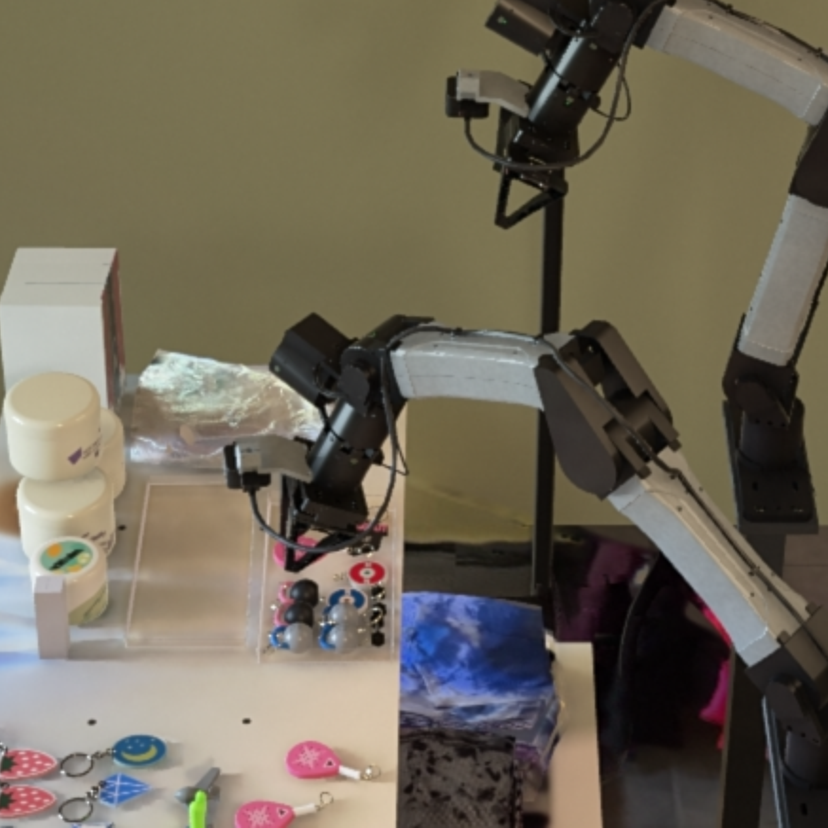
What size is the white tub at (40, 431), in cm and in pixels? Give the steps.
Real span ≈ 10.6 cm
Edges: (50, 373), (56, 481)
Span in pixels = √((56 − 50)² + (481 − 373)²) = 108 px
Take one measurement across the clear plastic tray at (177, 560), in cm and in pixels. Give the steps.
Real span ≈ 11.3 cm
Edges: (134, 558), (251, 565)
Span in pixels = √((251 − 134)² + (565 − 558)²) = 117 px
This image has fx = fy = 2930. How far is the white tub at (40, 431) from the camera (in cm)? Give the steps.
Depth = focal length × real span ÷ span in pixels = 2930 × 10.6 ÷ 108 = 287.6 cm
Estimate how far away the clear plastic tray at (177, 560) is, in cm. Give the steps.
Depth = focal length × real span ÷ span in pixels = 2930 × 11.3 ÷ 117 = 283.0 cm
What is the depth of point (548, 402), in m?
2.528
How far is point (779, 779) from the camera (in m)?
2.611
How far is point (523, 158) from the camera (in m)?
2.764
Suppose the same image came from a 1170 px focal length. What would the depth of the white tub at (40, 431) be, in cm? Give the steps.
Depth = focal length × real span ÷ span in pixels = 1170 × 10.6 ÷ 108 = 114.8 cm
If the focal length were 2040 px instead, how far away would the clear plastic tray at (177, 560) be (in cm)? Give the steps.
Depth = focal length × real span ÷ span in pixels = 2040 × 11.3 ÷ 117 = 197.0 cm
